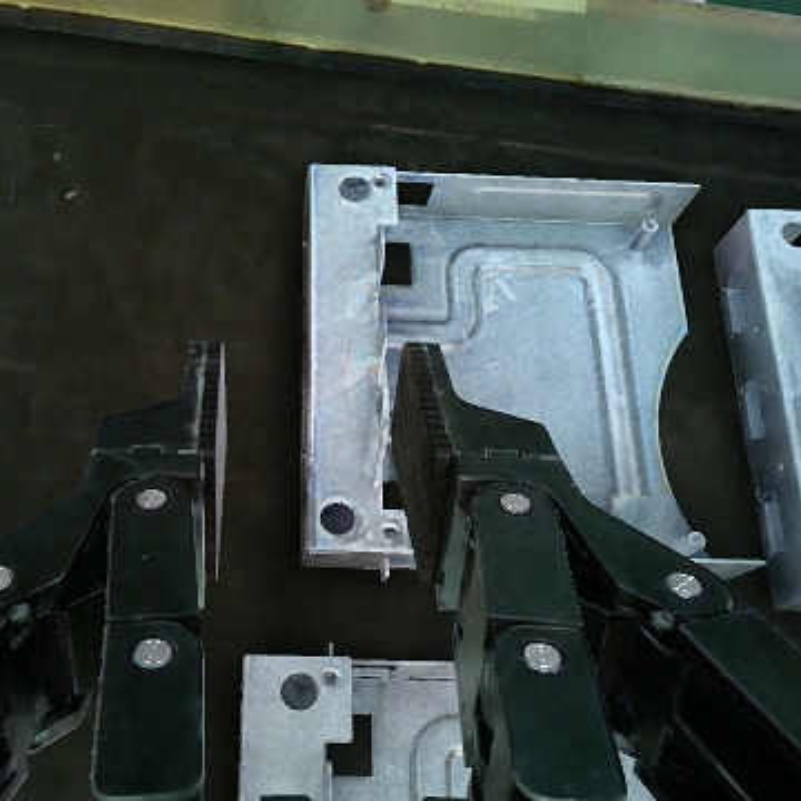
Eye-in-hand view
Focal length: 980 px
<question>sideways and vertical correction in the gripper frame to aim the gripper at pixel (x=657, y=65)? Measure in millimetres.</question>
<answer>You'd move 118 mm right and 21 mm up.</answer>
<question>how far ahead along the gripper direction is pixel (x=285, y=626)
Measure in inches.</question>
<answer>Something like 1.6 in.</answer>
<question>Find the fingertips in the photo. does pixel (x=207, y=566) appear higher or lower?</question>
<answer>Pixel (x=207, y=566) is lower in the photo.</answer>
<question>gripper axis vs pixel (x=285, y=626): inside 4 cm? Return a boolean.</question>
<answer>False</answer>
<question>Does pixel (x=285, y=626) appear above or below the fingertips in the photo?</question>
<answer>In the photo, pixel (x=285, y=626) is below the fingertips.</answer>
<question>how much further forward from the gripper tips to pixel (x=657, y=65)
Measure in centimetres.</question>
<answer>Approximately 17.5 cm.</answer>
